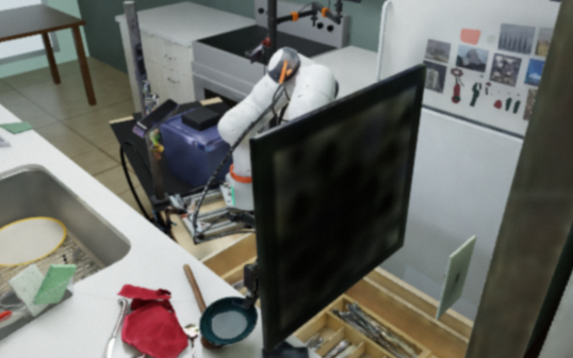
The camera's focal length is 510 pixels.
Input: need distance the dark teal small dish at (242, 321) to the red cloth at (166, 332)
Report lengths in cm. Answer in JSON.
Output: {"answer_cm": 17}
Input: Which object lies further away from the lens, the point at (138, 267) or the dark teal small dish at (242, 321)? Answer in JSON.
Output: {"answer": "point at (138, 267)"}
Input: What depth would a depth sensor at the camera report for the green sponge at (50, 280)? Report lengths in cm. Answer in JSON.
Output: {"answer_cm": 118}
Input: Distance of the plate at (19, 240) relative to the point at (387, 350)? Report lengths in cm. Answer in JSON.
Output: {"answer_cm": 132}
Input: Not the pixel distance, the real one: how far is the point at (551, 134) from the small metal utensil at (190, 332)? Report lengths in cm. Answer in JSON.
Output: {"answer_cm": 86}
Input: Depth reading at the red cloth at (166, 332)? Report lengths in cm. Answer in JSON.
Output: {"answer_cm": 113}
